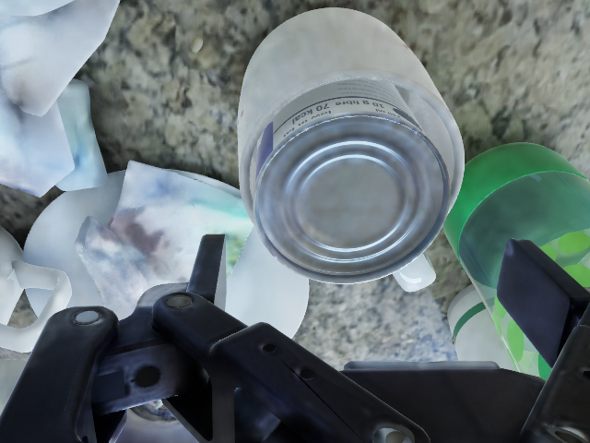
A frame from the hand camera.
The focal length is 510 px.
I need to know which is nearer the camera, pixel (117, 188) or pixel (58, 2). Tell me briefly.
Checking pixel (117, 188) against pixel (58, 2), the one with less depth is pixel (58, 2).
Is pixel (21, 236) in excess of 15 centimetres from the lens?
yes
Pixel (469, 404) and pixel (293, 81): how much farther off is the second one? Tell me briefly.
Pixel (293, 81) is more remote from the camera than pixel (469, 404) by 9.4 centimetres.
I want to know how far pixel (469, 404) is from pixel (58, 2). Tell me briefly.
Pixel (469, 404) and pixel (58, 2) are 14.9 centimetres apart.
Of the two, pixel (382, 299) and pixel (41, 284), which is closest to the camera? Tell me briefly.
Of pixel (382, 299) and pixel (41, 284), nearest the camera position is pixel (41, 284).
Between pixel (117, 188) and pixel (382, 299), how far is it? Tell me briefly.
From pixel (382, 299) to pixel (117, 188) it is 20.2 centimetres.
